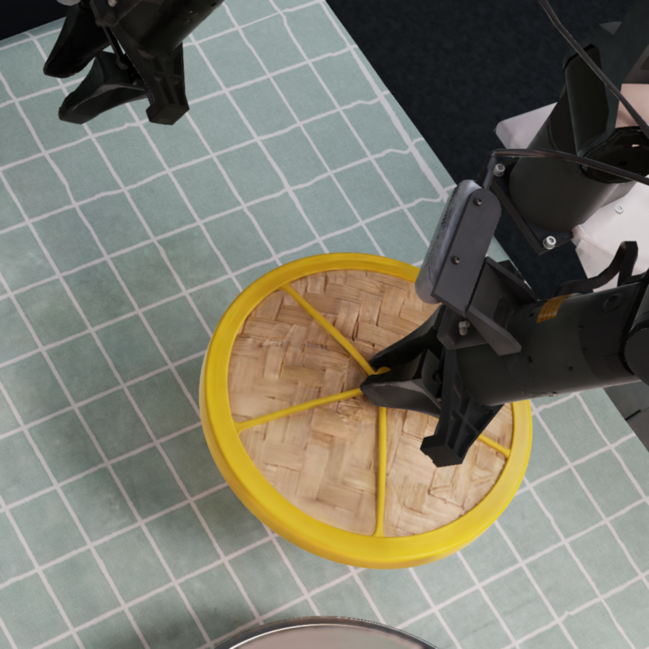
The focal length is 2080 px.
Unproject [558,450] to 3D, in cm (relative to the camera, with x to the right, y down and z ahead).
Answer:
(17.1, 9.2, 152.7)

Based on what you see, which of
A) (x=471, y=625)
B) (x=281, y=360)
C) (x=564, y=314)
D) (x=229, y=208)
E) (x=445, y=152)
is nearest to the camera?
(x=564, y=314)

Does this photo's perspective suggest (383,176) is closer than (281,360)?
No

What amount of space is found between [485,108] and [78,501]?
1327mm

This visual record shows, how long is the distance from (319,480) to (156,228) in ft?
0.969

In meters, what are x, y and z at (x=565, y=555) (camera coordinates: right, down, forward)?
(0.172, 0.165, 1.487)

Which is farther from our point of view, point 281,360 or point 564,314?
point 281,360

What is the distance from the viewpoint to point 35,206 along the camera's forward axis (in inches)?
58.91

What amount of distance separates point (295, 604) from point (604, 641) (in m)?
0.226

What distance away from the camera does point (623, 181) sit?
151.0cm

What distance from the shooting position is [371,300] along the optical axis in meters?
1.375

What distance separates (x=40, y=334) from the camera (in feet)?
4.748

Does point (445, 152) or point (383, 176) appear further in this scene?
point (445, 152)

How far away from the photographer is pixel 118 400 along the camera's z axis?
4.729 feet

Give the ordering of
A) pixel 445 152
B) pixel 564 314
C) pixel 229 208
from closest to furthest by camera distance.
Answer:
pixel 564 314, pixel 229 208, pixel 445 152

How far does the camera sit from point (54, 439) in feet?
4.637

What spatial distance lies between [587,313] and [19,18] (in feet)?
4.077

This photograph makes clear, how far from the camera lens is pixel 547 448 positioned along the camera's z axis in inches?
60.04

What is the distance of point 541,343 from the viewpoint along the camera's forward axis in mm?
1206

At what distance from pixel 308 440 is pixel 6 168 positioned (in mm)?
346

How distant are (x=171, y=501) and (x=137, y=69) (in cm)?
30.2

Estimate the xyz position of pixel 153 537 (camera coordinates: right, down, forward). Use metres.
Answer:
(-0.115, 0.143, 1.401)

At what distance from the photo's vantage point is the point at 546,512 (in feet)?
4.917
